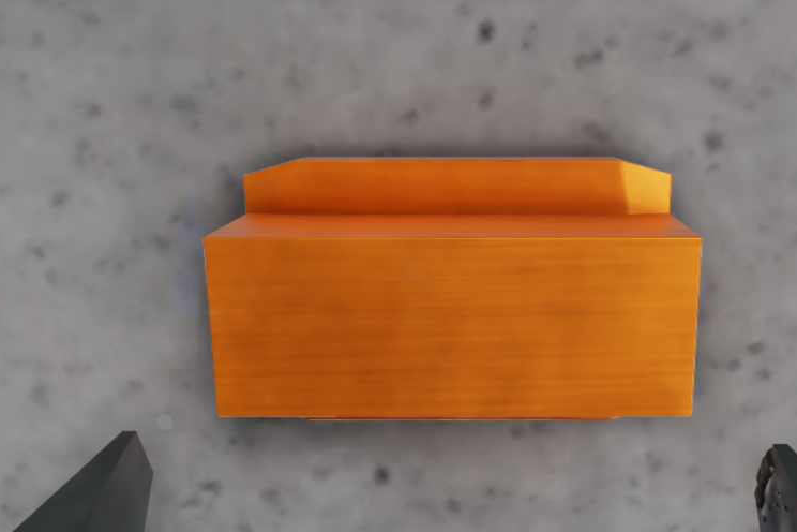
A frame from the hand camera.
the orange block at [513, 325] lateral offset from jaws (inches) = 0.3 to the right
gap fingertips the spot at [79, 290] (inches) = 2.7
the spot at [236, 375] lateral displacement relative to the gripper (inches) = 1.1 to the left
forward distance from the fingertips along the gripper's axis to the orange block at [513, 325] (inches) = 0.6
fingertips to the spot at [236, 375] along approach axis (inches) = 0.5
